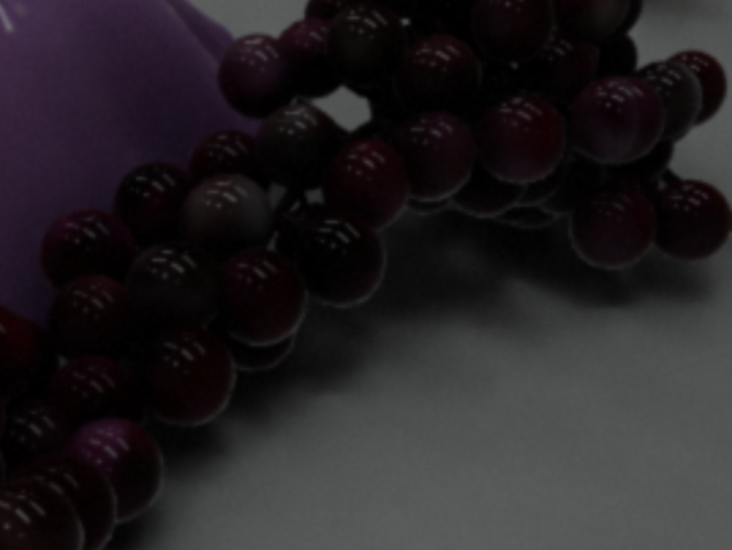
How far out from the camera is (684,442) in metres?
0.250

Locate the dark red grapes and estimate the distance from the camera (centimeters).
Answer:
(483, 137), 25.6 centimeters

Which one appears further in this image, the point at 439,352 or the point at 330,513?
the point at 439,352

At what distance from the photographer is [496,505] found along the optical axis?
22.9cm

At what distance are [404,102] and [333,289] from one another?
0.050 meters

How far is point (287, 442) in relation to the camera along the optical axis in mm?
238

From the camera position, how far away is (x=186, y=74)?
11.68 inches

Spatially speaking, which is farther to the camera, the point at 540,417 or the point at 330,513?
the point at 540,417

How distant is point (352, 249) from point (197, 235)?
3.0 centimetres

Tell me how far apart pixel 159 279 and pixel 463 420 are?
2.74 inches

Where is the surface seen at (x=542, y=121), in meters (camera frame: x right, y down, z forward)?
(0.035, -0.030, 0.253)

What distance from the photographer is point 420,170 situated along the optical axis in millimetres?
252

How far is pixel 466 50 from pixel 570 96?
3.9 centimetres

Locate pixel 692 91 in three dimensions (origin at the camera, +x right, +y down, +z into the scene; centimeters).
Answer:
(7.3, -4.1, 28.9)

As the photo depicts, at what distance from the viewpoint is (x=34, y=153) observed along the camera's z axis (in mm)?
252

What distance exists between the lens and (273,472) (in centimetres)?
23.0

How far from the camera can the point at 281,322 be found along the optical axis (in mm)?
230
